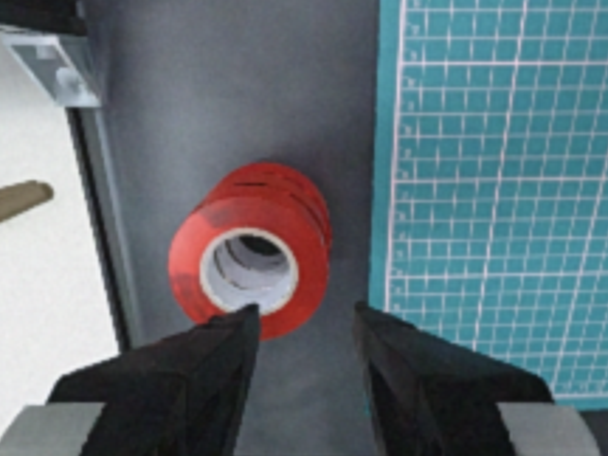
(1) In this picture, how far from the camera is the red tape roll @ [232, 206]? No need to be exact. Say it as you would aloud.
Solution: seventeen centimetres
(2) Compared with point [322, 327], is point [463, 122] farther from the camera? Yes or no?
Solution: no
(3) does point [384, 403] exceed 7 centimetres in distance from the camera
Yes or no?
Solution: yes
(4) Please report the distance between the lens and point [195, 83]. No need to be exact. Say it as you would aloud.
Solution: twenty-one centimetres
